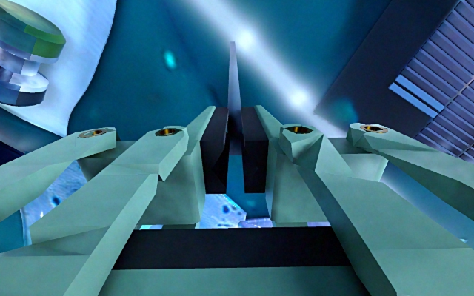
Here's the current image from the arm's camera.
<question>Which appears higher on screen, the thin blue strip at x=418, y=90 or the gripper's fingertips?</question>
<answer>the thin blue strip at x=418, y=90</answer>
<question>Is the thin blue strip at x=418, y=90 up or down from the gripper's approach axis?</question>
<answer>up</answer>
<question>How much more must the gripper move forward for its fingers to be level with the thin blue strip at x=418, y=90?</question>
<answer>4.1 centimeters</answer>
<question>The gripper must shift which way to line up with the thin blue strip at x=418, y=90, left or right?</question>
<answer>right</answer>
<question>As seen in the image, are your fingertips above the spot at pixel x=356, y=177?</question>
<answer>yes</answer>
